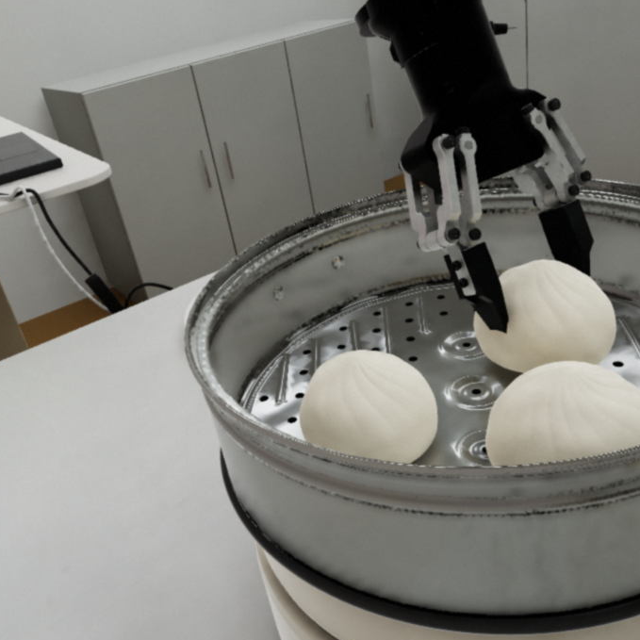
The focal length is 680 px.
Find the depth of the surface at column 360, row 496.
1: 248 mm 2: 131 mm 3: 37 mm 4: 70 mm
-> 1
Depth to the surface at column 0, row 504, please.
1: 395 mm 2: 601 mm
-> 2
Is the surface at column 544, row 101 nearer the camera than the surface at column 604, row 287, or is it the reverse?
1: the surface at column 544, row 101 2: the surface at column 604, row 287
-> 1
